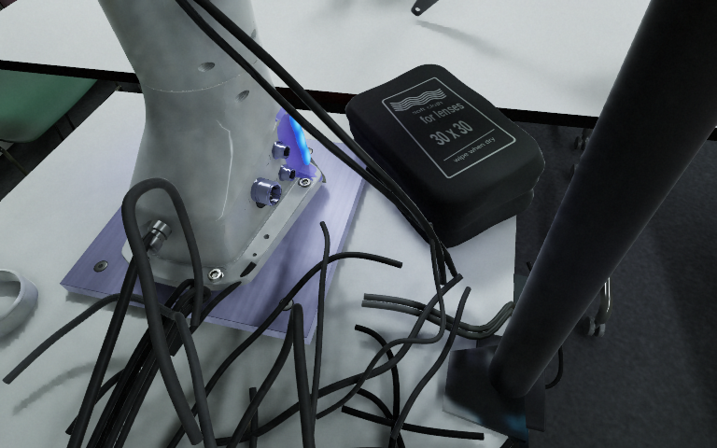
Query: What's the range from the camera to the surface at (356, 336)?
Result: Measured from the camera, the surface at (356, 336) is 0.380 m away.
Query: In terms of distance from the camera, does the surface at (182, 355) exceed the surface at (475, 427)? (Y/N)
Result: Y
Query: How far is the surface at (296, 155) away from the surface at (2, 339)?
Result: Measured point to point, the surface at (296, 155) and the surface at (2, 339) are 0.328 m apart.
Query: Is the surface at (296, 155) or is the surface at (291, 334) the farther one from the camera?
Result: For the surface at (296, 155) versus the surface at (291, 334), the deeper object is the surface at (296, 155).
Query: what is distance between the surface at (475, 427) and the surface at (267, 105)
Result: The direct distance between the surface at (475, 427) and the surface at (267, 105) works out to 0.322 m.
